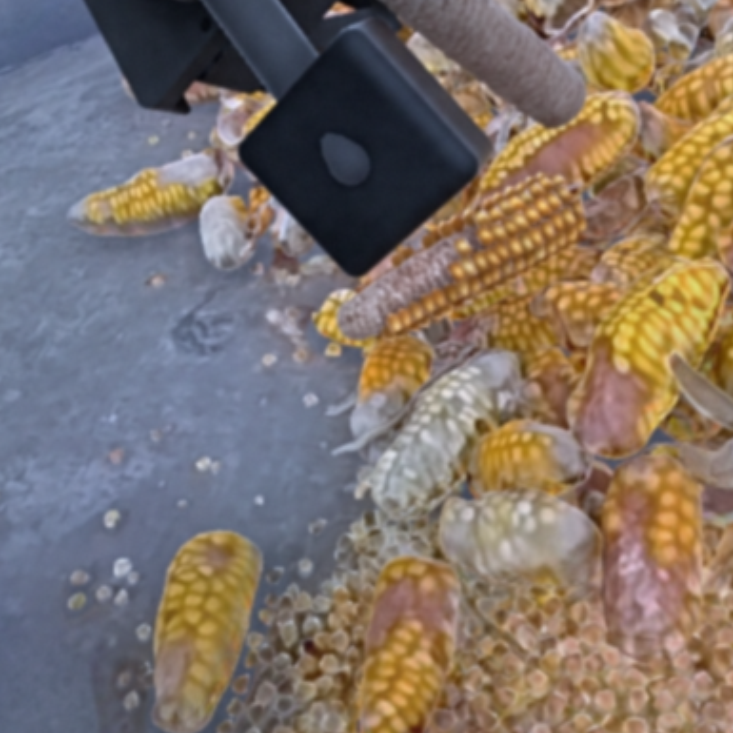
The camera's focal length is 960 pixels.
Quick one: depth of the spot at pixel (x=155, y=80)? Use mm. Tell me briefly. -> The depth is 257 mm.
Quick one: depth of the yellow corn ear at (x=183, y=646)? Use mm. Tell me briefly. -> The depth is 364 mm.
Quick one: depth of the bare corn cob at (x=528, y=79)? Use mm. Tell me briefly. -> The depth is 351 mm.
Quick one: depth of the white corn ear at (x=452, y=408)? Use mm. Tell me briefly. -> The depth is 397 mm.
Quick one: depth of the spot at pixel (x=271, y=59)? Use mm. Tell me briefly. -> The depth is 210 mm.
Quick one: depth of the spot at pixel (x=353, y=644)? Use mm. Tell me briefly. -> The depth is 380 mm.
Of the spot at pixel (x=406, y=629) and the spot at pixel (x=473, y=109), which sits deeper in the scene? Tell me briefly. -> The spot at pixel (x=473, y=109), it's more distant.
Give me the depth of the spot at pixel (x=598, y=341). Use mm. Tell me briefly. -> Somewhere near 347 mm.
